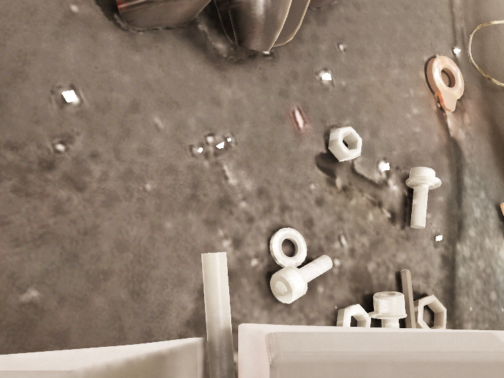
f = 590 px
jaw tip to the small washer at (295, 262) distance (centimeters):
6.8
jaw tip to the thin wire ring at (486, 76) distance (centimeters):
18.8
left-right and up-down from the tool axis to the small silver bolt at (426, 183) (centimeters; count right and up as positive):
[6.6, 2.1]
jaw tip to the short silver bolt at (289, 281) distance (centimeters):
5.6
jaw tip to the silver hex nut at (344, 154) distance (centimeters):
10.1
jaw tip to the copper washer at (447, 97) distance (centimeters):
16.2
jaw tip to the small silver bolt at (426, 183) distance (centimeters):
11.9
